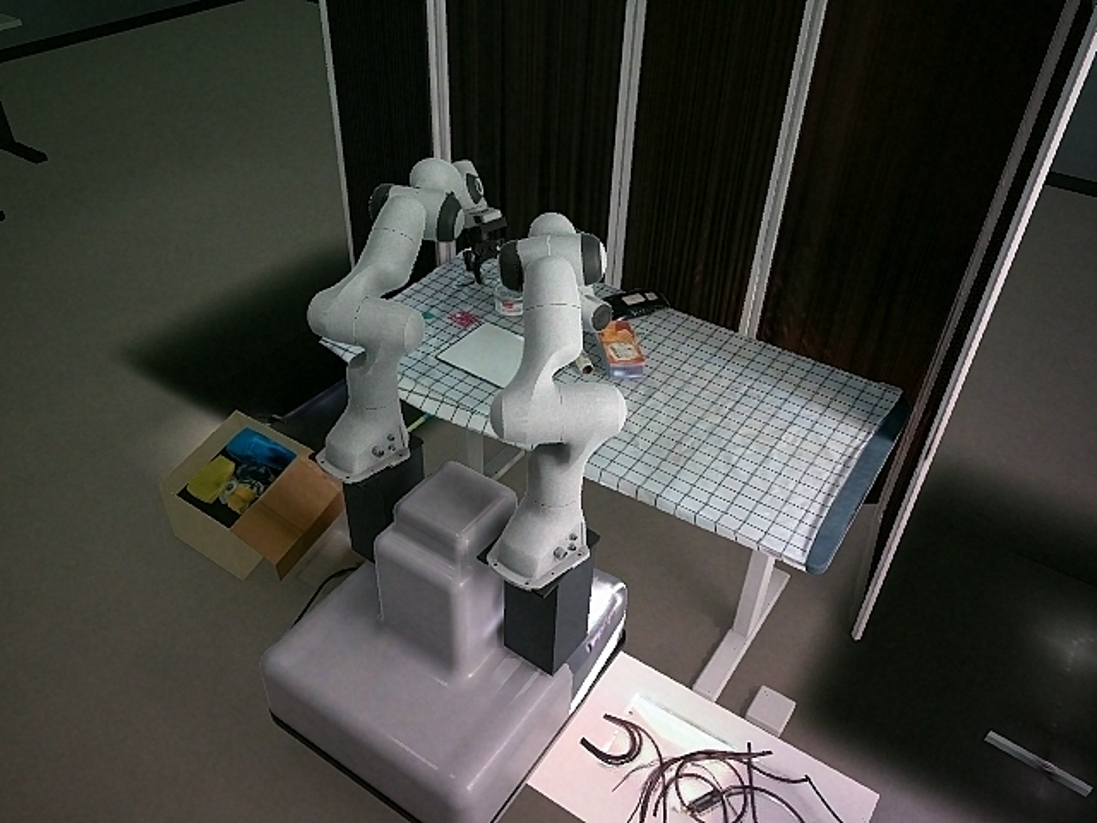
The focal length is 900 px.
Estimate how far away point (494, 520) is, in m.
1.918
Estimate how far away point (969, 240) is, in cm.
238.0
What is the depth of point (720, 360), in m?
2.425
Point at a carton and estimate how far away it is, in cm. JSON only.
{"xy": [316, 492], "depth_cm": 273.4}
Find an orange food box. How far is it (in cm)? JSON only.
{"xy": [609, 342], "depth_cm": 238.4}
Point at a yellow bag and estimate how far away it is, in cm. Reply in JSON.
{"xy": [215, 479], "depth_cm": 278.8}
